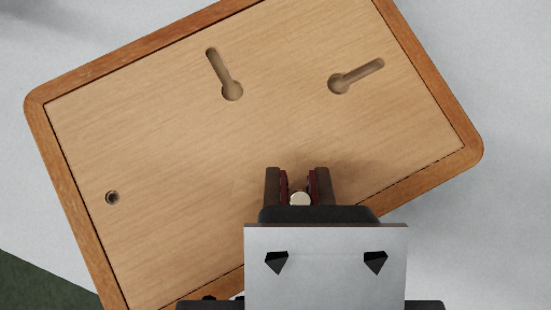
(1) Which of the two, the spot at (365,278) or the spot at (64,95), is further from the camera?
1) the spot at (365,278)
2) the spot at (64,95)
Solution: 2)
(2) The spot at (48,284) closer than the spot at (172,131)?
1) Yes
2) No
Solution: 2)
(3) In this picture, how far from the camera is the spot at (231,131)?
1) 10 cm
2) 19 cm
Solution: 2)
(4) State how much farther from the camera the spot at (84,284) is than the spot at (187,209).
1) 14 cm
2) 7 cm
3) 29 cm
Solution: 1)
